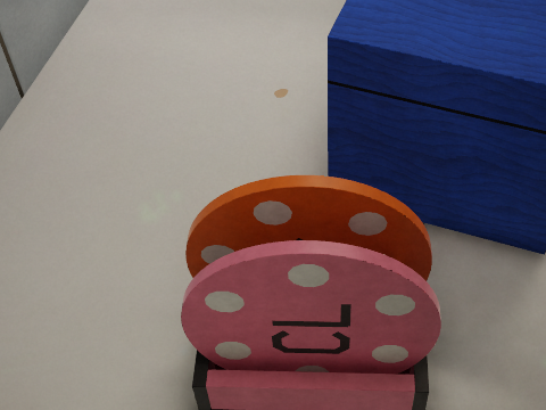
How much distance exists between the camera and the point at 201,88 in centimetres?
52.7

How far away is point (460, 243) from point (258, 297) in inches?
5.94

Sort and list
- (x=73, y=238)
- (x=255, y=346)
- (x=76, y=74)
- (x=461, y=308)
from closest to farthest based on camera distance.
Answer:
(x=255, y=346)
(x=461, y=308)
(x=73, y=238)
(x=76, y=74)

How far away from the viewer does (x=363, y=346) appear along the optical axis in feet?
1.180

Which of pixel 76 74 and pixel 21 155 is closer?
pixel 21 155

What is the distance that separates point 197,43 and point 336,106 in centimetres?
16.9

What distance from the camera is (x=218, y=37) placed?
555 mm

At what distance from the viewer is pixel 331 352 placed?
365 millimetres

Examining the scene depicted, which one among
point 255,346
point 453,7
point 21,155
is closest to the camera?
point 255,346

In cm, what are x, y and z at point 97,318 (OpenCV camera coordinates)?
(-8.5, 5.5, 42.9)

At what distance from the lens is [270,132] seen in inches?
19.72

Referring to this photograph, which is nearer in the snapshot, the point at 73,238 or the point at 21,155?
the point at 73,238

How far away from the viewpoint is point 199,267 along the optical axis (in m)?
0.376

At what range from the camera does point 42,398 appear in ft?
1.324

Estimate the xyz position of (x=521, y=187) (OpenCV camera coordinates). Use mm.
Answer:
(117, -8, 406)

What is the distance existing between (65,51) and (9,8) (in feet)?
0.184

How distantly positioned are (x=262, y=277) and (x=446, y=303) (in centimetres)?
13.5

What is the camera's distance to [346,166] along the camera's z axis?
1.452 ft

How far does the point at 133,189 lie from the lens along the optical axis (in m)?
0.479

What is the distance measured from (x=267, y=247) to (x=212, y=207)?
0.040m

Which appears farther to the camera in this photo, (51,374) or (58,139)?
(58,139)

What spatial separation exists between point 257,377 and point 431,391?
0.271ft

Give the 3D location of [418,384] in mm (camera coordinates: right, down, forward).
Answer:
(61, 75, 366)
